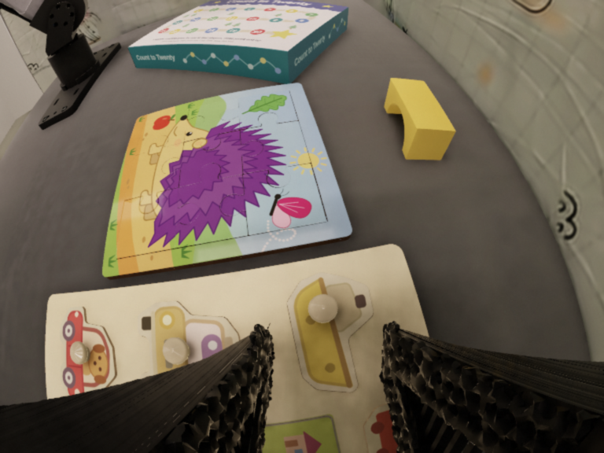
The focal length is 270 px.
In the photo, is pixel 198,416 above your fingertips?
no
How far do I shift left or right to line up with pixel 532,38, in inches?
6.4 inches right
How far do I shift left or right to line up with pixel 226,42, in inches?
2.9 inches left
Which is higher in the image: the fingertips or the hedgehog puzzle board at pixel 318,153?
the hedgehog puzzle board at pixel 318,153
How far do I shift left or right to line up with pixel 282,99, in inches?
0.9 inches left
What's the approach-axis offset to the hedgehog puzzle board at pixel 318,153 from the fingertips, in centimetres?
approx. 9.4 centimetres
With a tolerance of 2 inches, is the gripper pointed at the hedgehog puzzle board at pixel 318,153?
no
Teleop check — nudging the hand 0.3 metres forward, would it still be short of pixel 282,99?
no
